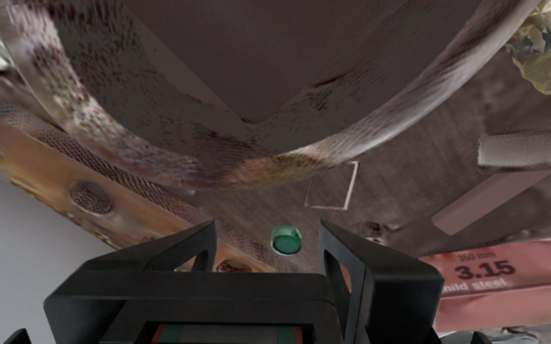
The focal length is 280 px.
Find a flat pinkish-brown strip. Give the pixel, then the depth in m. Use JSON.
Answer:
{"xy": [501, 190], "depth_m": 0.205}

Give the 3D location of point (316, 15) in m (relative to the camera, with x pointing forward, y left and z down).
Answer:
(0.120, -0.018, -0.066)

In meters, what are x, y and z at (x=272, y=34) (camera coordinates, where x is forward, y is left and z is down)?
(0.126, 0.002, -0.061)

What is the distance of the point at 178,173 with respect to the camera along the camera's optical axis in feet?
0.457

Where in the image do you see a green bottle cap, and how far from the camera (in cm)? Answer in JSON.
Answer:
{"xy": [282, 237], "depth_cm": 25.0}

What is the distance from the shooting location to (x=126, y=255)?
84mm

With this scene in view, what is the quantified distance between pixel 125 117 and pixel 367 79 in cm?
13.0

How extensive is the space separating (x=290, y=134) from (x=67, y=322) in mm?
122

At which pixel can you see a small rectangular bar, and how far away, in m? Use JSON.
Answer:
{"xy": [496, 153], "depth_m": 0.187}

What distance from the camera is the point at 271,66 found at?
0.133m

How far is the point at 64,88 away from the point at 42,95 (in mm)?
10

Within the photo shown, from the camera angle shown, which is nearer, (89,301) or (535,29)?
(89,301)

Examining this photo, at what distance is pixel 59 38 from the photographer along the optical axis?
0.401ft

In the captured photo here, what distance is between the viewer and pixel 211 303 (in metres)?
0.062

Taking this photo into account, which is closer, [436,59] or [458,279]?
[436,59]

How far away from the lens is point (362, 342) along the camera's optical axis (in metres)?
0.079

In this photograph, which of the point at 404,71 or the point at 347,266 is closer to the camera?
the point at 347,266

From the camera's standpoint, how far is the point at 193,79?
0.185 m

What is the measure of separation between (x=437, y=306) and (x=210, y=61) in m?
0.129

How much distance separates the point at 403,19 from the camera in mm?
154
